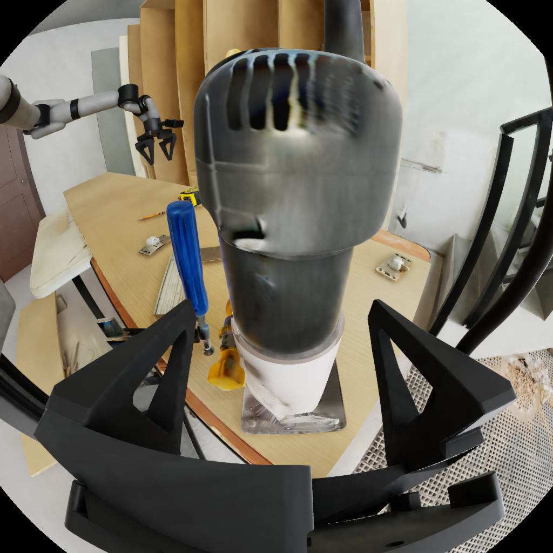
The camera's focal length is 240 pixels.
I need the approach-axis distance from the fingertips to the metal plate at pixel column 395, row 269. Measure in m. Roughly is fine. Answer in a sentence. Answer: The along-axis distance from the fingertips to the metal plate at pixel column 395, row 269 works out to 0.20 meters.
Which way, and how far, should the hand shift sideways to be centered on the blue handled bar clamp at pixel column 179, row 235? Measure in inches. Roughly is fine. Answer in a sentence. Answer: The left/right gap between the gripper fingers and the blue handled bar clamp at pixel column 179, row 235 measures 3 inches left.
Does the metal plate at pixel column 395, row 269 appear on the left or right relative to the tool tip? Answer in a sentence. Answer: From the hand's current position, the metal plate at pixel column 395, row 269 is to the right.
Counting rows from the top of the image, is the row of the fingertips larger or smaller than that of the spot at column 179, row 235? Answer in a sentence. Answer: The row number is larger for the fingertips.
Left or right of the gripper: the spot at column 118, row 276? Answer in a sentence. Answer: To bring the tool in line with the spot at column 118, row 276, nudge it left.
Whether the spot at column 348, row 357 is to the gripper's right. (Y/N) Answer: Y
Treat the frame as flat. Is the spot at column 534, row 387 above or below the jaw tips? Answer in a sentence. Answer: The spot at column 534, row 387 appears below the jaw tips in the frame.
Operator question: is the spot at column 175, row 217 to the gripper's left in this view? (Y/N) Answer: Y
